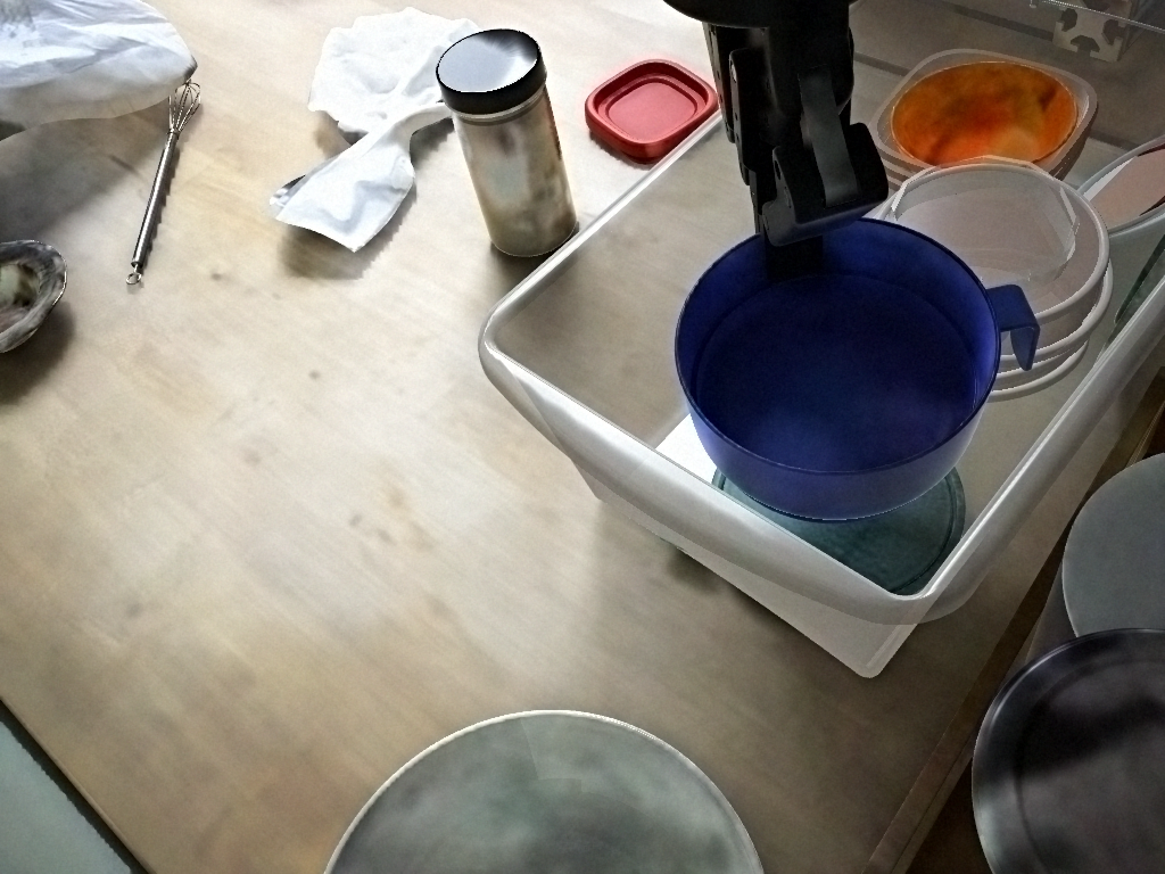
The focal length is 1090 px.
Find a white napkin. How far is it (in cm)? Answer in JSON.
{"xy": [368, 75], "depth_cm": 67.6}
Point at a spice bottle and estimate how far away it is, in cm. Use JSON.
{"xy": [506, 158], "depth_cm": 51.6}
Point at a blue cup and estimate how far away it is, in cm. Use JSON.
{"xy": [869, 395], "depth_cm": 40.4}
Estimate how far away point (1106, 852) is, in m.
0.178
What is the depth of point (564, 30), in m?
0.689
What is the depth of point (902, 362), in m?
0.408
